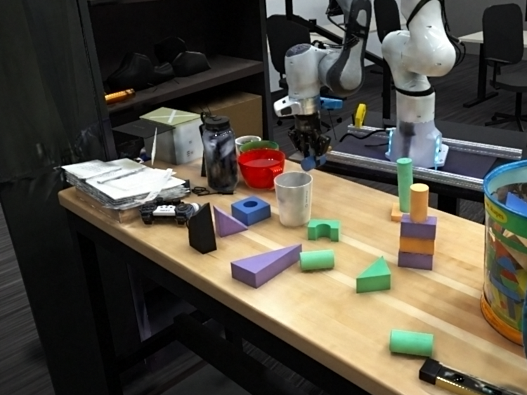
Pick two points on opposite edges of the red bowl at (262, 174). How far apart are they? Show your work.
Actual size ≈ 12.8 cm
Opposite edges: (239, 169), (283, 169)
Apparent size = 283 - 239 = 44 px
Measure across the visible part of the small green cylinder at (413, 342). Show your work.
Actual size ≈ 7.4 cm
Opposite edges: (390, 340), (433, 345)
Apparent size = √((433 - 390)² + (345 - 340)²) = 43 px
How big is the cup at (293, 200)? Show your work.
Actual size ≈ 14.3 cm
Opposite edges: (293, 171), (293, 226)
Apparent size = 226 - 171 = 55 px
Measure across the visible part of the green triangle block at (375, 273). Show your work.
Actual size ≈ 6.7 cm
Opposite edges: (358, 276), (389, 272)
Apparent size = √((389 - 358)² + (276 - 272)²) = 31 px
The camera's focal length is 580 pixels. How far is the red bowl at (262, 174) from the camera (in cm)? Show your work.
Distance = focal length × actual size / apparent size = 580 × 12.8 / 44 = 168.7 cm
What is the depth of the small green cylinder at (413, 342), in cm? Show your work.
Distance = focal length × actual size / apparent size = 580 × 7.4 / 43 = 99.8 cm
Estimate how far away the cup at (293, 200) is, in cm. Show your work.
Distance = focal length × actual size / apparent size = 580 × 14.3 / 55 = 150.8 cm
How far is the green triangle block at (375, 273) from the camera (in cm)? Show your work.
Distance = focal length × actual size / apparent size = 580 × 6.7 / 31 = 125.4 cm
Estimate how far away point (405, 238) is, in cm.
126.9
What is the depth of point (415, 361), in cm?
101.5
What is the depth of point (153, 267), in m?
1.448
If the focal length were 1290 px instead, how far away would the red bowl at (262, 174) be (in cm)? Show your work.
Distance = focal length × actual size / apparent size = 1290 × 12.8 / 44 = 375.3 cm
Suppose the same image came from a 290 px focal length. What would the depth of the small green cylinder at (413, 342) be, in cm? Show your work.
Distance = focal length × actual size / apparent size = 290 × 7.4 / 43 = 49.9 cm
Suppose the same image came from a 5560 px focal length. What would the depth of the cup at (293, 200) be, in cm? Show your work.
Distance = focal length × actual size / apparent size = 5560 × 14.3 / 55 = 1445.6 cm
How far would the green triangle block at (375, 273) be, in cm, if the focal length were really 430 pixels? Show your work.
Distance = focal length × actual size / apparent size = 430 × 6.7 / 31 = 92.9 cm
